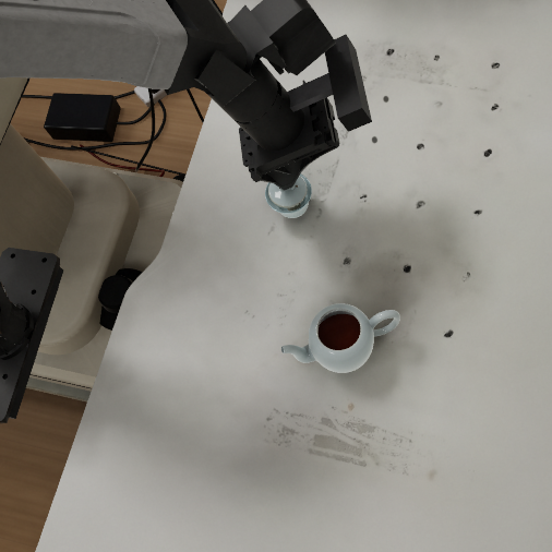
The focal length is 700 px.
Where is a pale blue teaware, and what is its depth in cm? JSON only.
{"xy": [297, 195], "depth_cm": 82.2}
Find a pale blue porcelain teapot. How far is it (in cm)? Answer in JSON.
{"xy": [330, 331], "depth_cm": 77.2}
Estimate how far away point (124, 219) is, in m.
1.47
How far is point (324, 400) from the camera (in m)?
0.78
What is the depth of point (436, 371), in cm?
78.4
